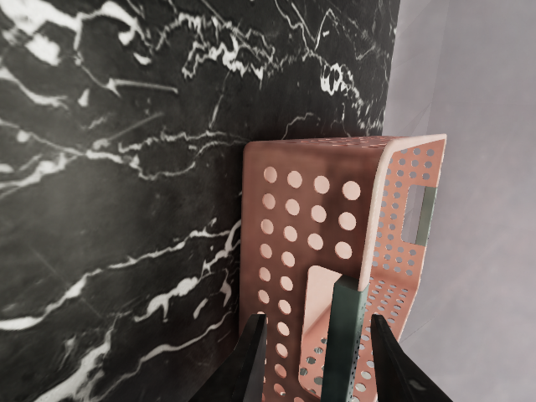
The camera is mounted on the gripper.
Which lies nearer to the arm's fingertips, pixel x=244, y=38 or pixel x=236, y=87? Pixel x=236, y=87.
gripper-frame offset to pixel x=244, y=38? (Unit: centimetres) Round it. 4 cm to the left, 15 cm up, 4 cm forward.
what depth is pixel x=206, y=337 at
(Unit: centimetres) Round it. 18 cm.
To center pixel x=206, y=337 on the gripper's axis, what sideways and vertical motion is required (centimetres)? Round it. 6 cm to the left, 1 cm down.
